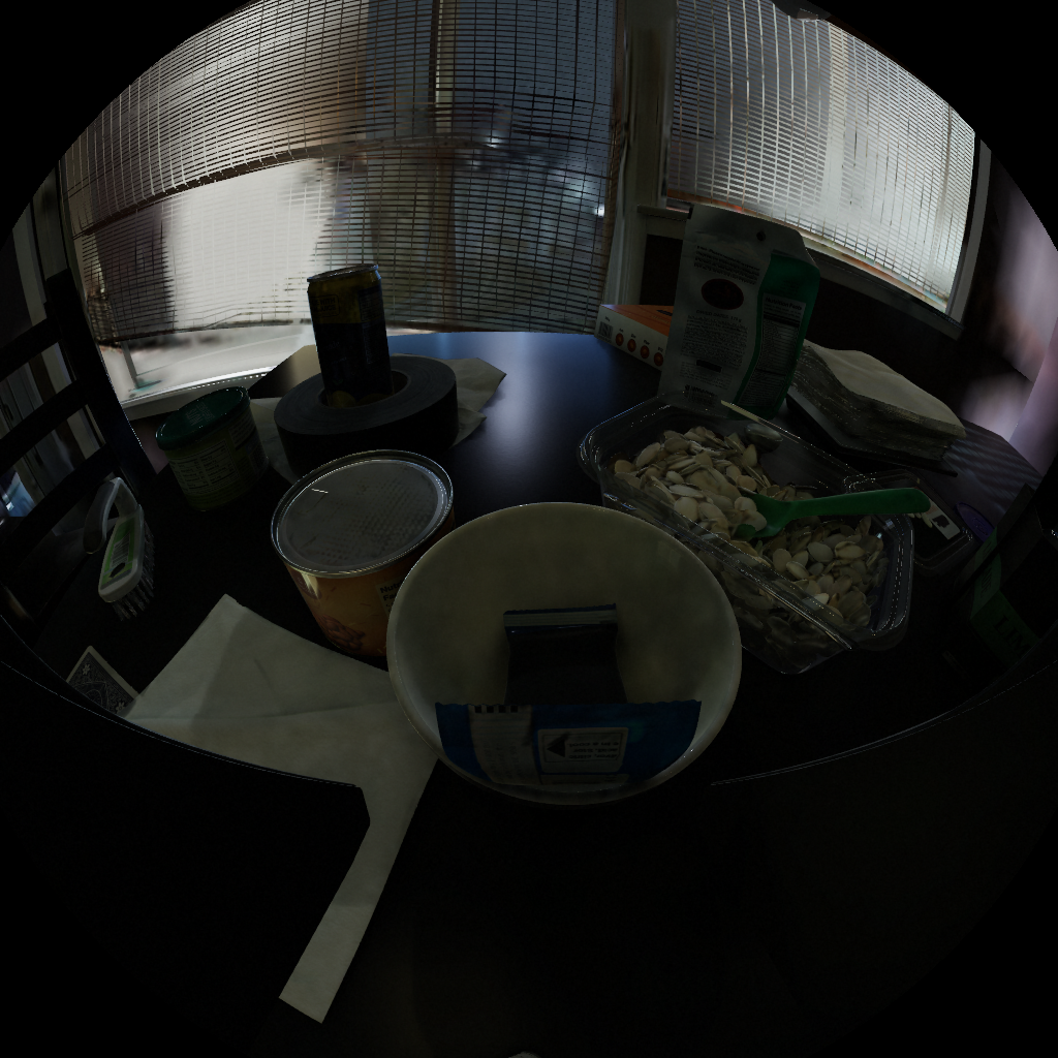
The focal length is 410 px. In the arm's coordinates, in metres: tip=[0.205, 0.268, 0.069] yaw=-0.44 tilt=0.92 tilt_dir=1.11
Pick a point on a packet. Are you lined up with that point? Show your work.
Packet: at (549, 701)
Going straight down, the gripper lands at: (526, 841)
Error right in the image ≈ 0.006 m
Error up in the image ≈ 0.043 m
Image right, in the arm's axes = (cos(yaw), sin(yaw)) = (cos(-0.44), sin(-0.44)) = (0.905, -0.426)
Image up, in the arm's axes = (-sin(yaw), cos(yaw)) = (0.426, 0.905)
Move = error right · image right + error up · image up = 0.006 · (0.905, -0.426) + 0.043 · (0.426, 0.905) = (0.024, 0.036) m
Target = tip + move = (0.205, 0.268) + (0.024, 0.036) = (0.229, 0.304) m
Distance to move = √(0.024² + 0.036²) = 0.043 m
Lined up (within 0.02 m)? 0.043 ≥ 0.02, so no
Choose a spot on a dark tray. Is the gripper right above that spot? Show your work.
Dark tray: at (819, 429)
Going straight down, the gripper lands at: (526, 841)
Error right in the image ≈ 0.272 m
Error up in the image ≈ 0.281 m
Image right, in the arm's axes = (cos(yaw), sin(yaw)) = (cos(-0.44), sin(-0.44)) = (0.905, -0.426)
Image up, in the arm's axes = (-sin(yaw), cos(yaw)) = (0.426, 0.905)
Move = error right · image right + error up · image up = 0.272 · (0.905, -0.426) + 0.281 · (0.426, 0.905) = (0.366, 0.138) m
Target = tip + move = (0.205, 0.268) + (0.366, 0.138) = (0.571, 0.406) m
Distance to move = √(0.366² + 0.138²) = 0.391 m
Lined up (within 0.02 m)? 0.391 ≥ 0.02, so no
